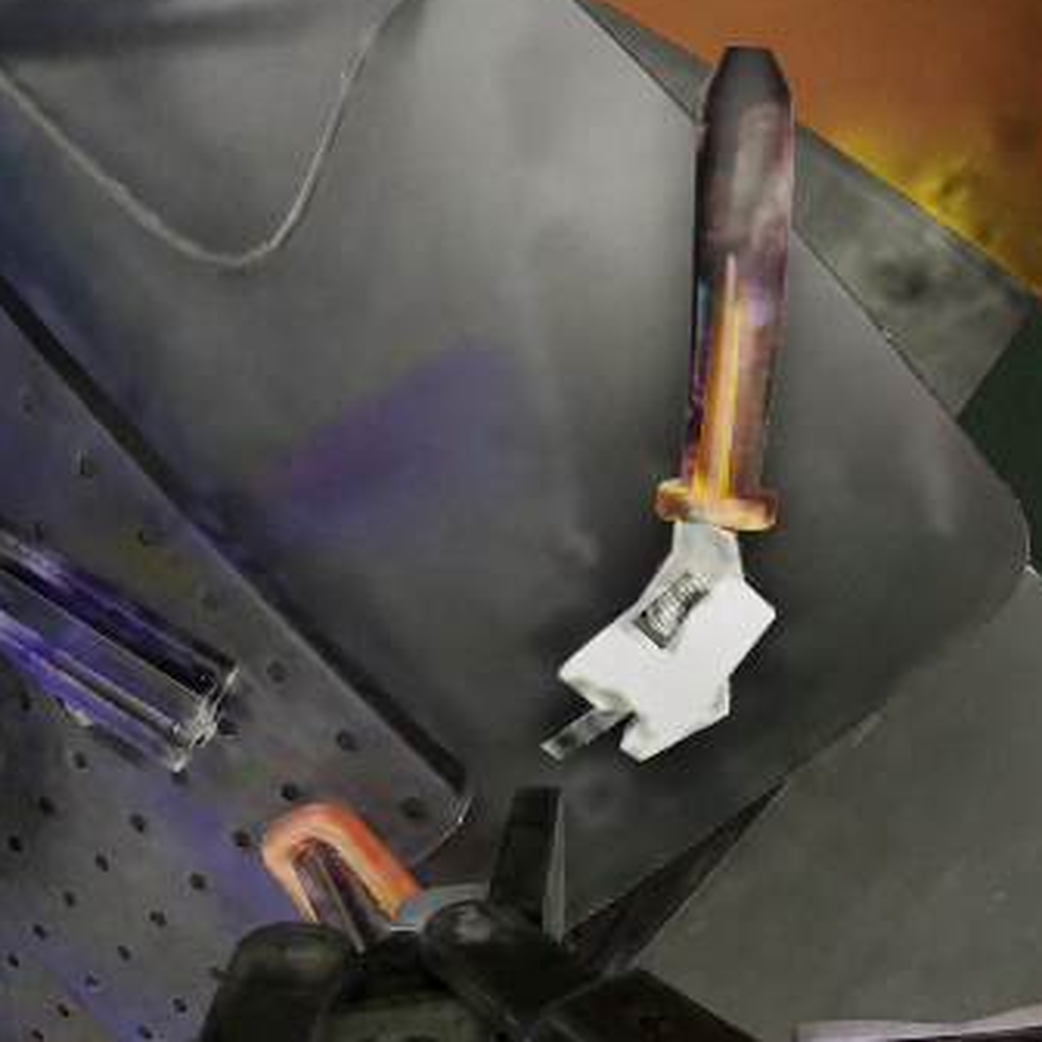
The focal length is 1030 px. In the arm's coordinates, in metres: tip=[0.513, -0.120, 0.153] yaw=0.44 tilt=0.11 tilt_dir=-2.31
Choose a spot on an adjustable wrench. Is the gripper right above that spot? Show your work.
Adjustable wrench: at (721, 441)
Where the gripper would land: (799, 630)
Offset right in the image ~ -0.020 m
Offset up in the image ~ 0.049 m
Image right, in the arm's axes = (cos(yaw), sin(yaw)) = (cos(0.44), sin(0.44)) = (0.905, 0.426)
Image up, in the arm's axes = (-sin(yaw), cos(yaw)) = (-0.426, 0.905)
Move = offset right * image right + offset up * image up = -0.020 * (0.905, 0.426) + 0.049 * (-0.426, 0.905) = (-0.039, 0.036) m
New position = tip + move = (0.513, -0.120) + (-0.039, 0.036) = (0.474, -0.084) m
Length of the move = sqrt((-0.039)**2 + 0.036**2) = 0.053 m
Lined up (within 0.02 m)? 0.053 >= 0.02, so no
